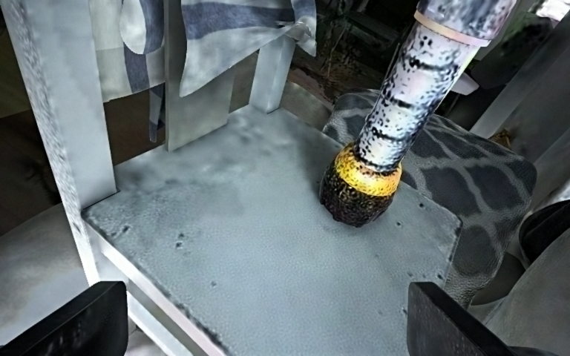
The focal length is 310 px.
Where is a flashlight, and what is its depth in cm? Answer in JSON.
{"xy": [397, 114], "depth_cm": 22.6}
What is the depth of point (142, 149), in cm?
137.1
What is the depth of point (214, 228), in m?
0.25
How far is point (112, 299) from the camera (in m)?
0.08
